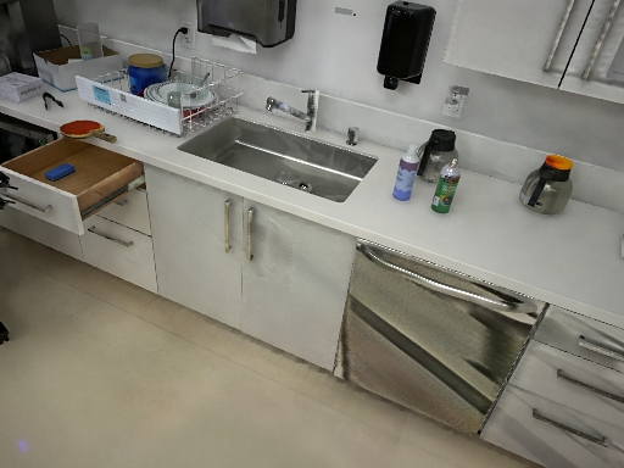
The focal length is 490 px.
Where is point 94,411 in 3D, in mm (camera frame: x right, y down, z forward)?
(-849, 692, 1896)

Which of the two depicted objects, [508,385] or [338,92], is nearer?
[508,385]

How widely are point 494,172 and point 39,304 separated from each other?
6.993 ft

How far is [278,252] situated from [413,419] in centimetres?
90.0

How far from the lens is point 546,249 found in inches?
61.69

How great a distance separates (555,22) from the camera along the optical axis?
4.332 ft

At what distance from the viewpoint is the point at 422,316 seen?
1663mm

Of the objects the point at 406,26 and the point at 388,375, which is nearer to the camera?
the point at 406,26

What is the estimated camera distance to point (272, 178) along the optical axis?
2.04 metres

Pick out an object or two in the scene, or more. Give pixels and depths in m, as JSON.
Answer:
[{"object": "dishwasher door", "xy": [421, 333], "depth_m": 1.707}, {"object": "foam block", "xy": [65, 170], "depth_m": 1.940}, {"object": "carafe", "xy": [540, 196], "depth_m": 1.703}, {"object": "drawer", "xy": [574, 332], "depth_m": 1.431}]

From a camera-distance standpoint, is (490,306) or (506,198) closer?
(490,306)

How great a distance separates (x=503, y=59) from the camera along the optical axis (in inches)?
55.90

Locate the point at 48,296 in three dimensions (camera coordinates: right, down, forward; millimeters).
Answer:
(-1277, 304, 2351)

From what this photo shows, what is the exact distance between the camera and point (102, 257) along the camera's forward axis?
2.34 meters

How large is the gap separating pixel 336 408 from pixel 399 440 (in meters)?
0.27

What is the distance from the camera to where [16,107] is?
2.03m

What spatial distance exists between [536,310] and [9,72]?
2380mm

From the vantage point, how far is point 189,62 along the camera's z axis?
7.459 ft
